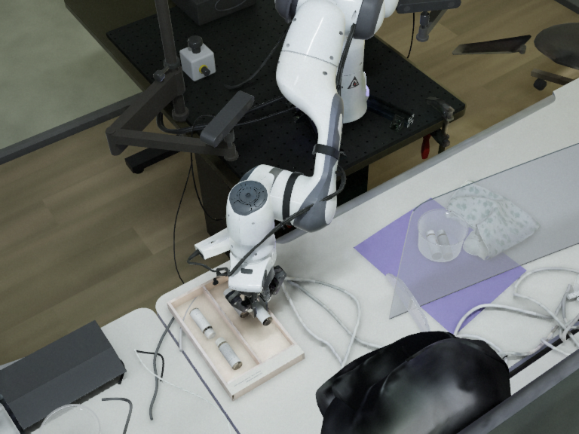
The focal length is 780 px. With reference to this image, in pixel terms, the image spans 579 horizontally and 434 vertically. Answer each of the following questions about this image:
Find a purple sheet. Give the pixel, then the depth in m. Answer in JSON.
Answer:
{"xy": [481, 292], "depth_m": 1.768}

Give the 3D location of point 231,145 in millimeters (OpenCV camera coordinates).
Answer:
(-132, -163, 1795)

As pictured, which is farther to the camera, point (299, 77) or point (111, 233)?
point (111, 233)

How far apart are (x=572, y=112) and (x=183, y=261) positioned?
1.388 metres

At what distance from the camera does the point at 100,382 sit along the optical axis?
1.599 meters

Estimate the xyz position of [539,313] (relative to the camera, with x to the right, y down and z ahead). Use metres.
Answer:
(0.551, 0.212, 1.729)

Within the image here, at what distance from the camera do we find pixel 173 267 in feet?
9.086

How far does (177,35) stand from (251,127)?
493 mm

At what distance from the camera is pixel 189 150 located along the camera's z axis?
182.2 centimetres

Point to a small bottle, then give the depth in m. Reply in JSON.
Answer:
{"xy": [206, 325], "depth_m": 1.694}

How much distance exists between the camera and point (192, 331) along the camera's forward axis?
171.4cm

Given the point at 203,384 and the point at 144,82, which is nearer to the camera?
the point at 203,384

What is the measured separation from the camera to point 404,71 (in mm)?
2243

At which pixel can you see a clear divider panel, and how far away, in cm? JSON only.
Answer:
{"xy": [516, 204], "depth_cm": 158.9}

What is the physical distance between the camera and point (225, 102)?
2.160m

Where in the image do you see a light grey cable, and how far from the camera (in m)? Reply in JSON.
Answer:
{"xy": [468, 334], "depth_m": 1.687}

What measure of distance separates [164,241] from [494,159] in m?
1.293

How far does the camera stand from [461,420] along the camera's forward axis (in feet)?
3.681

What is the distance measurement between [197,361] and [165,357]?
71 millimetres

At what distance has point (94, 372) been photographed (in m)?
1.607
